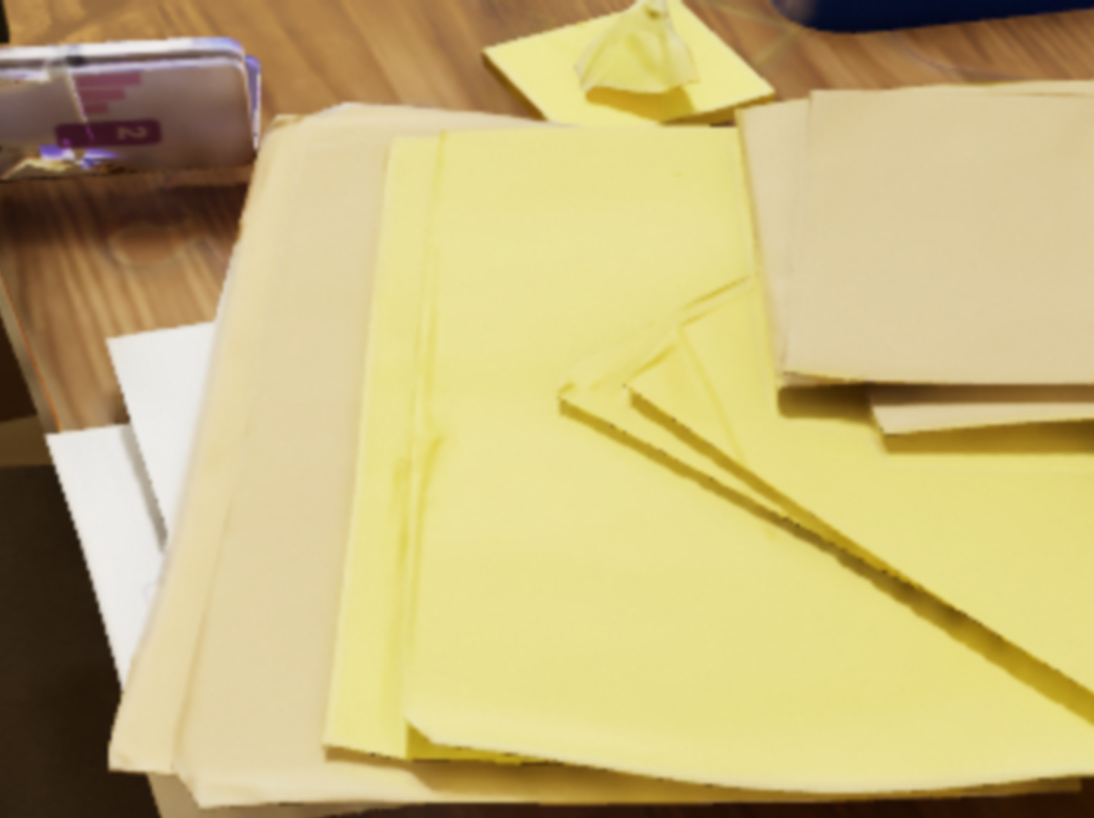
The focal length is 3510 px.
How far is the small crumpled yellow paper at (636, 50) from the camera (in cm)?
124.2
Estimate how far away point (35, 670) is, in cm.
153.5
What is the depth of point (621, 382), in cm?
101.0
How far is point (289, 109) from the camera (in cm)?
123.8
